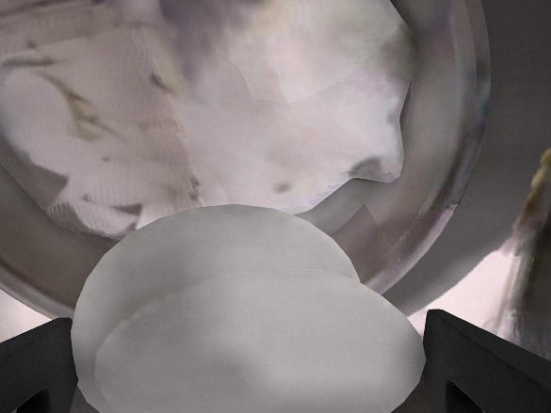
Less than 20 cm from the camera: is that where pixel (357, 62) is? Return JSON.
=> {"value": false}
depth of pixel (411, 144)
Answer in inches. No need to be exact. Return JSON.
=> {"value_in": 13}
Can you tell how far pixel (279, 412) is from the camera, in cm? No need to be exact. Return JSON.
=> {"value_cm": 11}
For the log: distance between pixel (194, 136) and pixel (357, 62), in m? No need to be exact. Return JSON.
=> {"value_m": 0.11}
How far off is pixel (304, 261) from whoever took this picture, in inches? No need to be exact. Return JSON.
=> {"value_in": 4}
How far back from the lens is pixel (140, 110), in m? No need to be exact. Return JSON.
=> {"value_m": 0.31}
